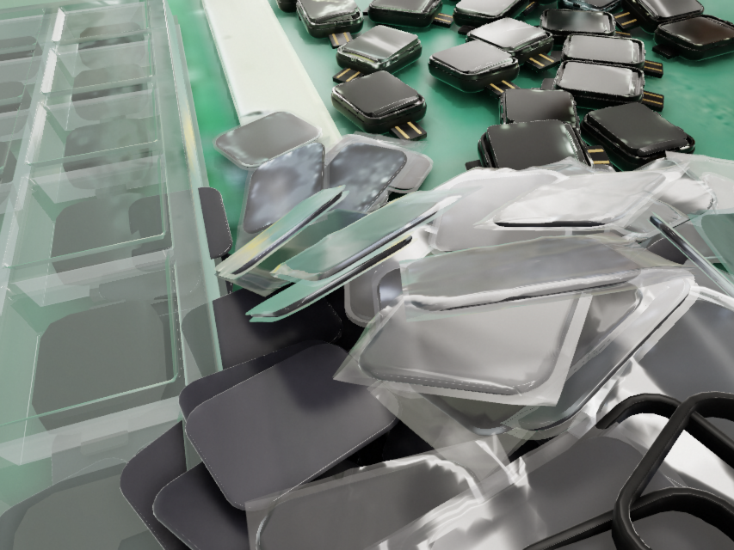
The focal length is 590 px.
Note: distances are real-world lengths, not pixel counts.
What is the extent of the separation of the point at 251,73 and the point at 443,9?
143mm

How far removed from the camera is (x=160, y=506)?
118mm

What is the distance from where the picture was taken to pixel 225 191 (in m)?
0.253

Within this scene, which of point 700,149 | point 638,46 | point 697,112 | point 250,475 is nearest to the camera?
point 250,475

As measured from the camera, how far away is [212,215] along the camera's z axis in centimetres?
21.7

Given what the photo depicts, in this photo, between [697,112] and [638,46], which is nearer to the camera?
[697,112]

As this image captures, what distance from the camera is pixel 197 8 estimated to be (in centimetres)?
41.1

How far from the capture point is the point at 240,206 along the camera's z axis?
24.5 centimetres

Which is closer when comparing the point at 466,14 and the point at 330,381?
the point at 330,381

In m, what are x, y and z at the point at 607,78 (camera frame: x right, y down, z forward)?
(0.116, -0.095, 0.282)

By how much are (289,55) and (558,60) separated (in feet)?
0.486

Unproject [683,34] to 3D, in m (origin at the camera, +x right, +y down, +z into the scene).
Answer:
(0.172, -0.130, 0.315)

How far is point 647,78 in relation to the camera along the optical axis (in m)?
0.302

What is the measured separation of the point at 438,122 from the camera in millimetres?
279

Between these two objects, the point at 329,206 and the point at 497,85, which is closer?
the point at 329,206

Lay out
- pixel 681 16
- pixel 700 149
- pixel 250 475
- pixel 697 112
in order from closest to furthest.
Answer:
pixel 250 475
pixel 700 149
pixel 697 112
pixel 681 16

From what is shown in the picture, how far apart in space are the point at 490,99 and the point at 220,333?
193 millimetres

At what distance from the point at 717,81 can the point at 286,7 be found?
0.836 ft

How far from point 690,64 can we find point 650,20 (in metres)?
0.039

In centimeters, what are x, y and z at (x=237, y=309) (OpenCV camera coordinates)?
(-3.8, 1.0, 17.4)

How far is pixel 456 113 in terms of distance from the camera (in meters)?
0.284

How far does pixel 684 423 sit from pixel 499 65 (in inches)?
9.13

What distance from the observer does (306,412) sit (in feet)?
0.419
